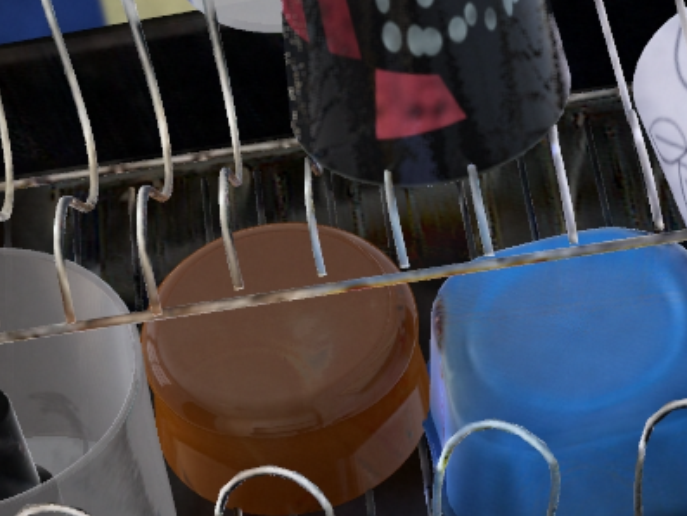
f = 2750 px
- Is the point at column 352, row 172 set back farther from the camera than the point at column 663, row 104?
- No.
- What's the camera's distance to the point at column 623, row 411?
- About 34.1 inches.
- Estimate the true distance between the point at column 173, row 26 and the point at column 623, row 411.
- About 10.5 inches.
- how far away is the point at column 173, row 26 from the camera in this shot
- About 40.9 inches.
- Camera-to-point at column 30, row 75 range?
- About 41.3 inches.
